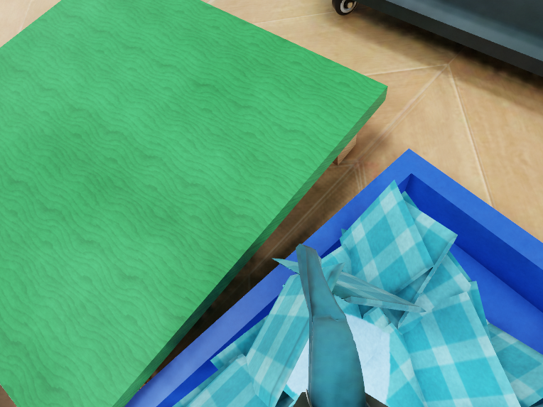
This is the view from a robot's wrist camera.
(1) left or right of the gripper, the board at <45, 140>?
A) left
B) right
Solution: A
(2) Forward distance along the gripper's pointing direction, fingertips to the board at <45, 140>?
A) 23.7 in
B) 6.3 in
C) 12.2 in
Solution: C
